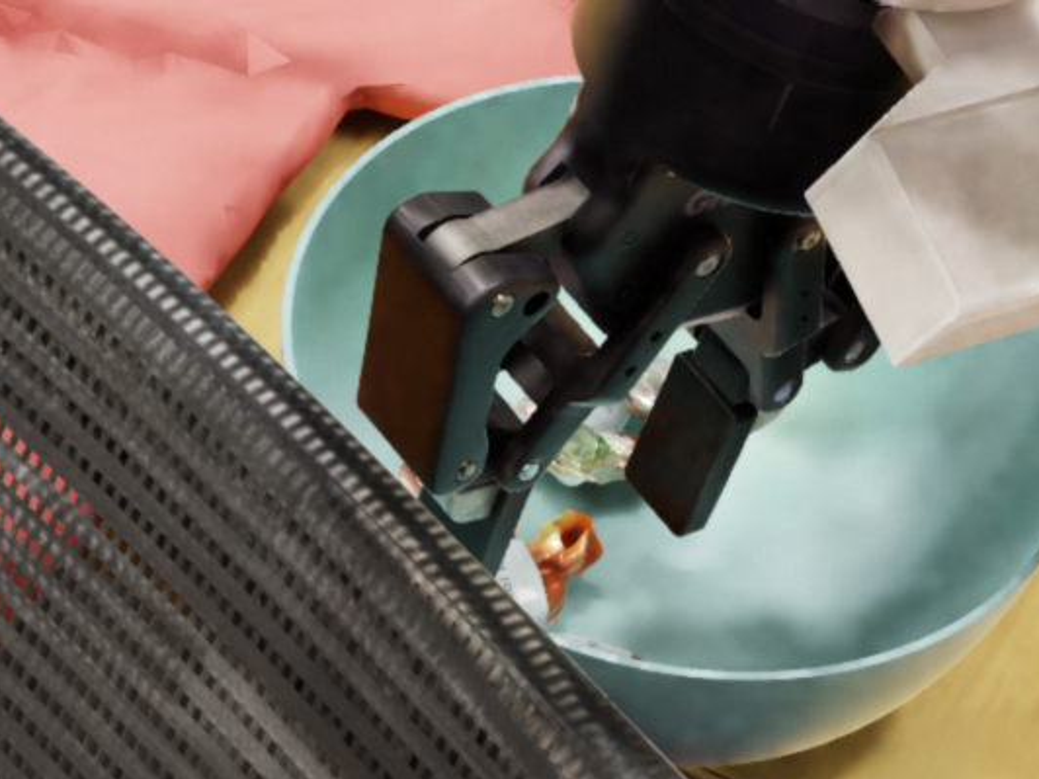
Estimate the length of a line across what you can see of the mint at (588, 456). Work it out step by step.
Real span ~ 1.3 cm
Edges: (566, 483), (604, 439)
Span in pixels = sqrt((604 - 566)**2 + (483 - 439)**2) = 58 px
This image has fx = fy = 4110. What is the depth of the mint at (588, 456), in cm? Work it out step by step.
Distance from the camera = focal length * real span / span in pixels = 4110 * 1.3 / 58 = 92.1 cm
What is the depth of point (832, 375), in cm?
92.7
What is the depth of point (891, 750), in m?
0.882
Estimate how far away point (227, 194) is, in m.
0.925
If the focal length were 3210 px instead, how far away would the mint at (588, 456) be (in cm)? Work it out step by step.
Distance from the camera = focal length * real span / span in pixels = 3210 * 1.3 / 58 = 71.9 cm
